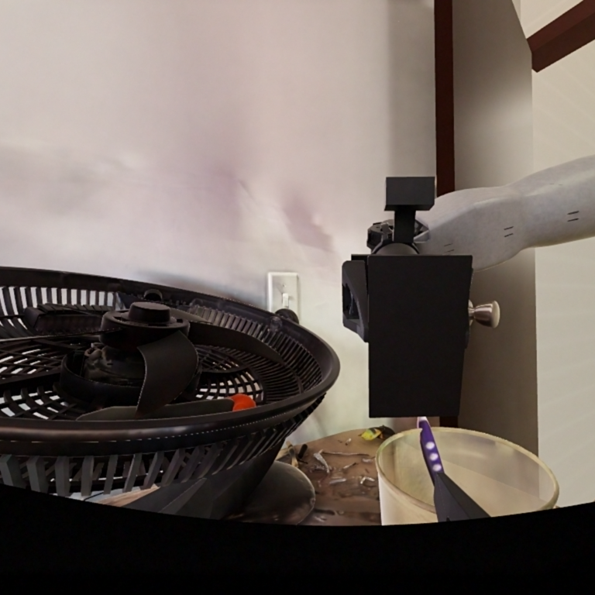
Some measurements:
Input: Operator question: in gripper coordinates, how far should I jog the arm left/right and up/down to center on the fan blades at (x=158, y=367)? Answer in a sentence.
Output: You'd move 6.3 in left and 1.3 in down.
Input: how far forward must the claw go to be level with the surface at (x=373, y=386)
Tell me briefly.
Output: The surface at (x=373, y=386): 4.4 in.
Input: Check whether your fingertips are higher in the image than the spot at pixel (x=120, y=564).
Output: Yes.
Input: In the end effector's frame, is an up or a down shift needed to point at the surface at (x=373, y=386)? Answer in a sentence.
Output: Move down.
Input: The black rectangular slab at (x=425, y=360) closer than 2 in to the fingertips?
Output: no
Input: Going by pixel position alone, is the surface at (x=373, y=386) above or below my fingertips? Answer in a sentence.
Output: The surface at (x=373, y=386) appears above the fingertips in the image.
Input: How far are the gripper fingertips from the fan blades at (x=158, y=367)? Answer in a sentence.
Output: The fan blades are 8.9 in away.
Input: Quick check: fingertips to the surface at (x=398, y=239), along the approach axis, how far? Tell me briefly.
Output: Around 8.5 in forward.
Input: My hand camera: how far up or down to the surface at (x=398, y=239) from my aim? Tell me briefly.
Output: Roughly 3.1 in up.
